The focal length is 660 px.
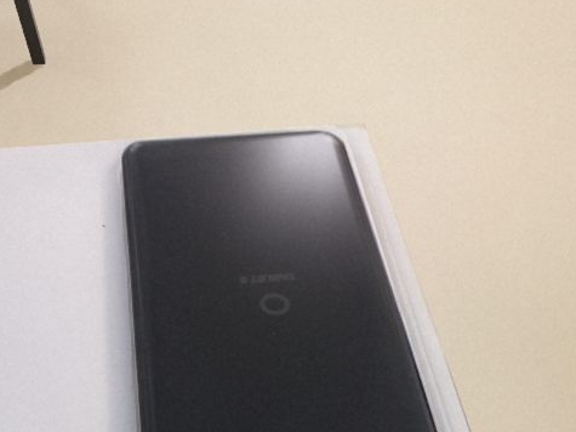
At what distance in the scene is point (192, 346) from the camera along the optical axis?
0.313 m

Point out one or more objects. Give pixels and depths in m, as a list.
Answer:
- black tablet [226,347]: 0.314 m

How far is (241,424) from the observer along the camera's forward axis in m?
0.294

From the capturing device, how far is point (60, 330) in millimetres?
326

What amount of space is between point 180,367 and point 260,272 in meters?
0.062

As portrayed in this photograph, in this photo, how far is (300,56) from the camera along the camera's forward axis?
1539mm

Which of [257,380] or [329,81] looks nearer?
[257,380]

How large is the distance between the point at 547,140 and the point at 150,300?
52.21 inches

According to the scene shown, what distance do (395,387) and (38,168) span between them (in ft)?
0.749

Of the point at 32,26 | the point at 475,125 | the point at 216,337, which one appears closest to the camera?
the point at 216,337

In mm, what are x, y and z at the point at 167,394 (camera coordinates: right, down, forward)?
(-53, 79, 299)

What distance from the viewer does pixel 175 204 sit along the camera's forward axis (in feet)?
1.177

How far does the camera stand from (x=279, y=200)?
1.201ft

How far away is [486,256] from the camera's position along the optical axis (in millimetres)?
1261

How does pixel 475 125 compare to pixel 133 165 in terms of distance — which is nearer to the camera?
pixel 133 165

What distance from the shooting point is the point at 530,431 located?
3.500 feet

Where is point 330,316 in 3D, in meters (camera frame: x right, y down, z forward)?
(0.021, 0.050, 0.328)

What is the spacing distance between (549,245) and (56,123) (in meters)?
1.014
